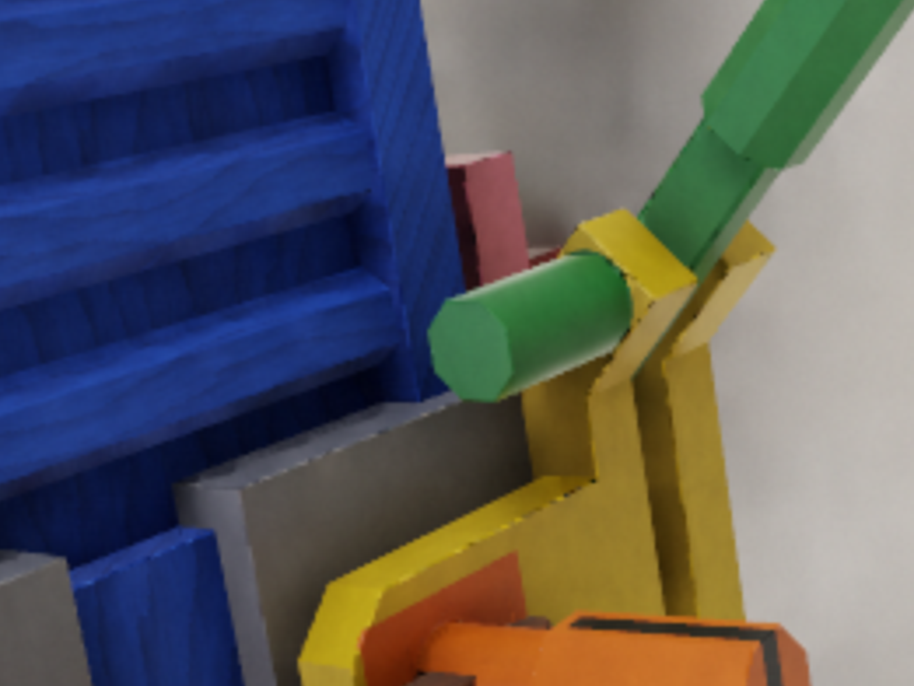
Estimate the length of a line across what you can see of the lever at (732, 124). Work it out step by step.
Actual size ≈ 1.6 cm
Endpoints: (700, 101), (792, 167)
Size in pixels = √((792 - 700)² + (167 - 101)²) = 113 px
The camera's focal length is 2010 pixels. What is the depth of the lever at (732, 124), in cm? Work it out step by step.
Depth = focal length · actual size / size in pixels = 2010 · 1.6 / 113 = 28.5 cm
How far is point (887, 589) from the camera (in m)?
0.40
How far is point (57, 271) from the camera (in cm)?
24.5
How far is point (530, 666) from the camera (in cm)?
25.9
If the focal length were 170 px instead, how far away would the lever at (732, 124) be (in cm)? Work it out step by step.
Depth = focal length · actual size / size in pixels = 170 · 1.6 / 113 = 2.4 cm
